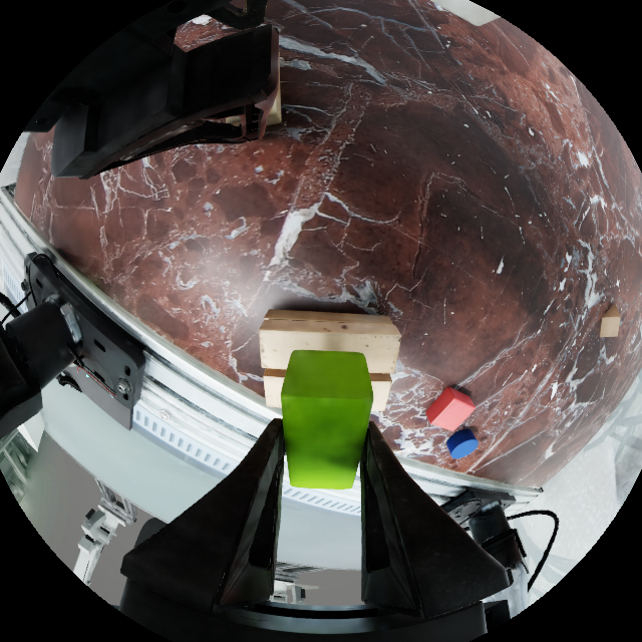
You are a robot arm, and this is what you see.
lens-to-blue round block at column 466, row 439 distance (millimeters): 179
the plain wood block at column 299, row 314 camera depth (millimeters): 143
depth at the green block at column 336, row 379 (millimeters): 80
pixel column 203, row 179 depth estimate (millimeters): 117
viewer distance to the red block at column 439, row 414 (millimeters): 163
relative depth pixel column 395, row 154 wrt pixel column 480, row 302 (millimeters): -32
